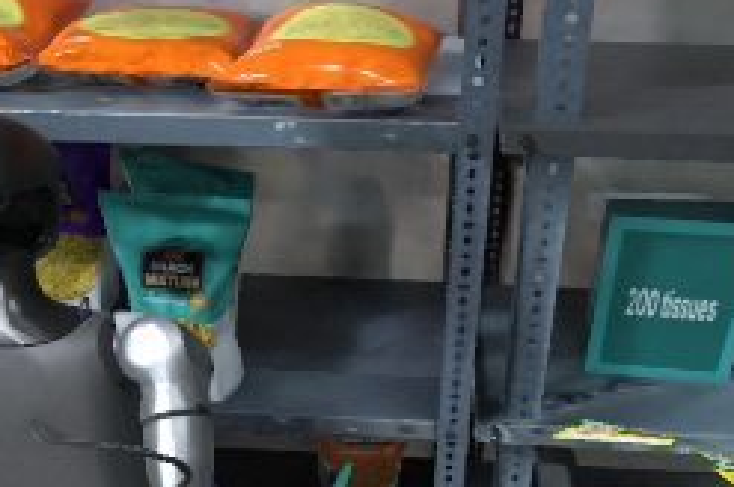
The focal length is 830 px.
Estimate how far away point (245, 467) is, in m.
1.537
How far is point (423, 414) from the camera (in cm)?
106.0
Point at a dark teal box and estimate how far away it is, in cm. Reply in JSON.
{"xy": [676, 256], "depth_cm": 103.5}
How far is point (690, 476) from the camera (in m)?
1.529
